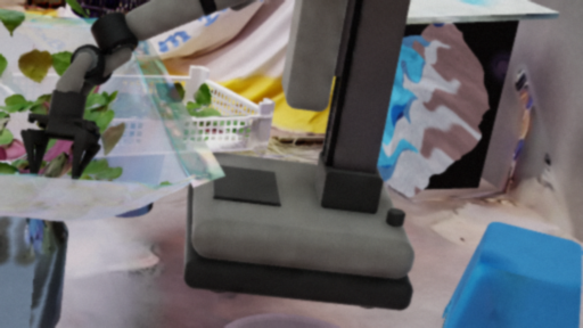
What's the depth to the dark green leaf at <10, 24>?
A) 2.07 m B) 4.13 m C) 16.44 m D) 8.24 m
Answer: A
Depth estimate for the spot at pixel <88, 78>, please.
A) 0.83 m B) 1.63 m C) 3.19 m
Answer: B
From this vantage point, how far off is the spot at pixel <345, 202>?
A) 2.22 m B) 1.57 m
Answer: A
